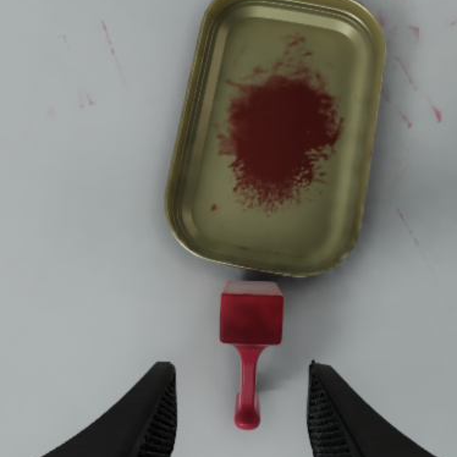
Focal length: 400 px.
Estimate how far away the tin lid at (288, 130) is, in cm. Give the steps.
Physical size ~ 8.7 cm
Edge pixels: (180, 112), (373, 144)
Size in the image = sqrt((373 - 180)**2 + (144 - 112)**2) = 196 px
Depth = focal length * physical size / size in the image = 400 * 8.7 / 196 = 17.8 cm
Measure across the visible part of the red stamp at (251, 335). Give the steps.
Physical size ~ 5.5 cm
Edge pixels: (251, 281), (251, 430)
Size in the image = 430 - 281 = 149 px
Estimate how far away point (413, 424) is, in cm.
17.2
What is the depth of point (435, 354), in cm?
17.6
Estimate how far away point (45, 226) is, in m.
0.18
